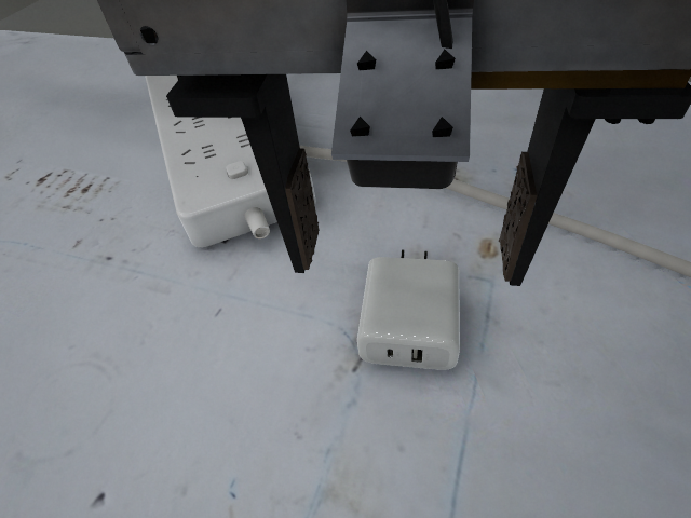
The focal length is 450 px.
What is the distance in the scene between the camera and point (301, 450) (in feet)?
0.654

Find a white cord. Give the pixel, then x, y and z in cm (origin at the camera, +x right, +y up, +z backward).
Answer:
(680, 263), at (17.8, -0.3, -23.7)

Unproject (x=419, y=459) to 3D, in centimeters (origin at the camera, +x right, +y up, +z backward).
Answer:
(3.2, -8.6, -19.2)

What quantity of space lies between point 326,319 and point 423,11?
17.3cm

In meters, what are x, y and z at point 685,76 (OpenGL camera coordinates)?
(0.080, 0.043, -0.105)

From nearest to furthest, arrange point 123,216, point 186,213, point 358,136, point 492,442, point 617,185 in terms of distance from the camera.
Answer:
1. point 358,136
2. point 492,442
3. point 186,213
4. point 617,185
5. point 123,216

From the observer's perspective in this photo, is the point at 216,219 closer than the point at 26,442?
No

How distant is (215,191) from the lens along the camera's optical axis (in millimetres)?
278

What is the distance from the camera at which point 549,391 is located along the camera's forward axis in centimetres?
20.6

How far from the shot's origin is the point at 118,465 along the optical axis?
0.665ft

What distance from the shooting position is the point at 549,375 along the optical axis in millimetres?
212

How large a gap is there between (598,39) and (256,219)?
0.209m

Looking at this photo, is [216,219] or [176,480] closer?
[176,480]

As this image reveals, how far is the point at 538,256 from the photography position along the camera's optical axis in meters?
0.258

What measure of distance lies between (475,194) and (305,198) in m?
0.153

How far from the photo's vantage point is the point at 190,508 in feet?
0.617

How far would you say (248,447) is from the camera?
202 millimetres

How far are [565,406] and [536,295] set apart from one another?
62 millimetres

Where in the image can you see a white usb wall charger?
(417, 338)
